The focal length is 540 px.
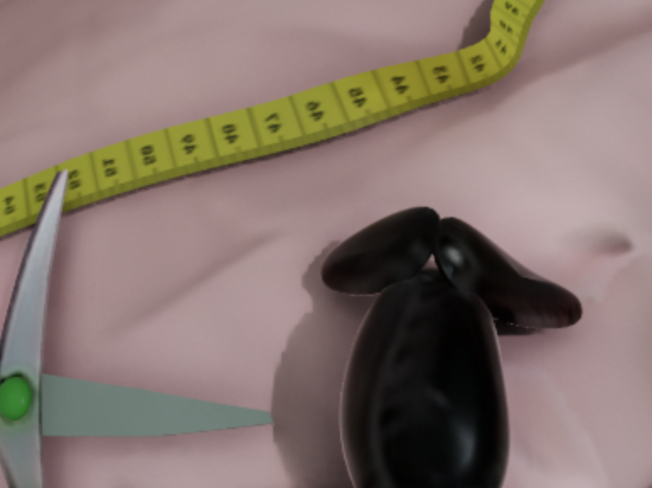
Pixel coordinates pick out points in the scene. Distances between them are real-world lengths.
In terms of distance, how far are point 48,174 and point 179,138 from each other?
35mm

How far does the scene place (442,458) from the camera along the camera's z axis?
65mm

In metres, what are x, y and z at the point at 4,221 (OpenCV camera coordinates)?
(-0.081, -0.007, 0.120)

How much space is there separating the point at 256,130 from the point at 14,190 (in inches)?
2.53

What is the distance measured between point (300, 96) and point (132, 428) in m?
0.079

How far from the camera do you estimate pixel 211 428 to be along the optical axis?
91 mm

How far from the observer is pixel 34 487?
8.7 centimetres

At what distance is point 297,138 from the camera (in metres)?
0.119

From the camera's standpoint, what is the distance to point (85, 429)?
0.093 metres

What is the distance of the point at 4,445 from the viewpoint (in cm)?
9.2

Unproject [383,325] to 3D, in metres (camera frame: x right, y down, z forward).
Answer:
(0.008, 0.012, 0.076)

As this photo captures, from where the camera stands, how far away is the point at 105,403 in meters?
0.095

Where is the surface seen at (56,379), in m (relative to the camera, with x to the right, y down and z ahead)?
(-0.056, 0.027, 0.098)

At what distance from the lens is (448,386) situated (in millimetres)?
69

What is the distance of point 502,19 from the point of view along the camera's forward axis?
0.127 meters
